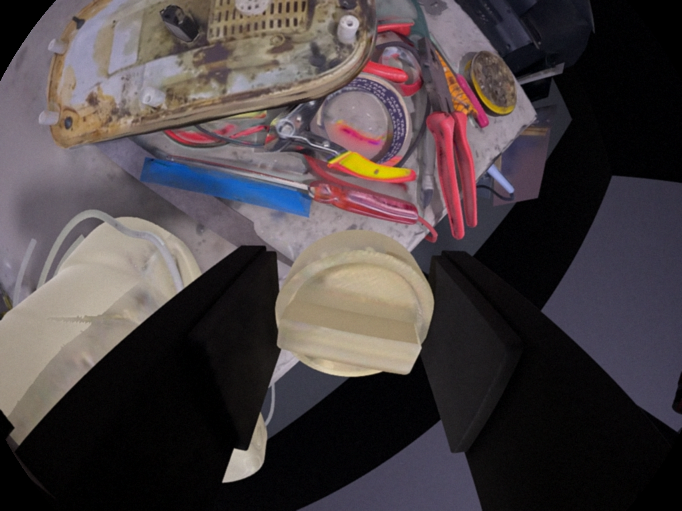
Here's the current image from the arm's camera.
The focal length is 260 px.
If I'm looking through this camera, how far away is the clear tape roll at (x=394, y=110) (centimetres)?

The clear tape roll at (x=394, y=110) appears at a camera distance of 24.1 cm.

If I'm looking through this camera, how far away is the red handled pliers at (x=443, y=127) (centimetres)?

The red handled pliers at (x=443, y=127) appears at a camera distance of 22.9 cm.

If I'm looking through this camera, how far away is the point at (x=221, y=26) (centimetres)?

The point at (x=221, y=26) appears at a camera distance of 14.7 cm.

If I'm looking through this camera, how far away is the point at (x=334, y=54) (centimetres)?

The point at (x=334, y=54) appears at a camera distance of 17.0 cm.

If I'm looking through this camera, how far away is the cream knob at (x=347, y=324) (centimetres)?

The cream knob at (x=347, y=324) appears at a camera distance of 5.7 cm.

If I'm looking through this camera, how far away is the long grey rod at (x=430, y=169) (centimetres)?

The long grey rod at (x=430, y=169) appears at a camera distance of 26.3 cm.

